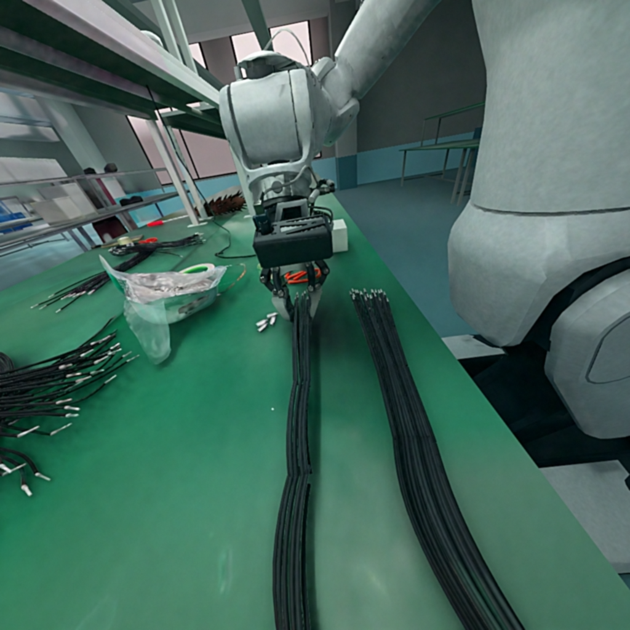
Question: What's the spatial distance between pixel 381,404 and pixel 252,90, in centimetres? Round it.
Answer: 36

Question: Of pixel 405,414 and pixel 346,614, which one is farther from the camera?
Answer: pixel 405,414

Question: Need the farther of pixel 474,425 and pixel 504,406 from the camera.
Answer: pixel 504,406

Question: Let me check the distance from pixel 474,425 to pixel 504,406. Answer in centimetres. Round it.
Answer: 56

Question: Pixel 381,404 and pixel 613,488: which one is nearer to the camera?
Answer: pixel 381,404

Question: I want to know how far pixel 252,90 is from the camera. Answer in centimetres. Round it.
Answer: 22

